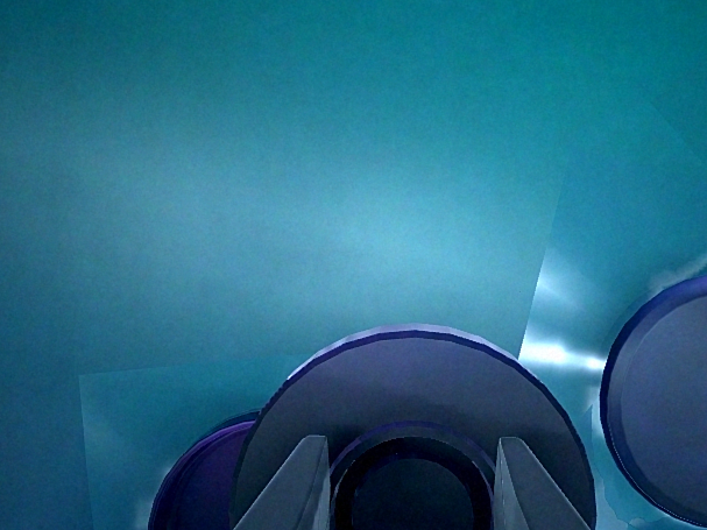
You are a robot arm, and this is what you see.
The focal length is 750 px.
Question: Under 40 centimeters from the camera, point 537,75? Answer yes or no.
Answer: Yes.

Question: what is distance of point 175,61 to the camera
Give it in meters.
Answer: 0.196 meters.

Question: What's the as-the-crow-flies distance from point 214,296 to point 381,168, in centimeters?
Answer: 5.4 centimeters.

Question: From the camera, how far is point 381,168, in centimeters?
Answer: 19.3 centimeters.

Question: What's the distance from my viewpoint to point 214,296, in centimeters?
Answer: 19.8 centimeters.

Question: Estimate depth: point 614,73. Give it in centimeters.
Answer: 18.7 centimeters.

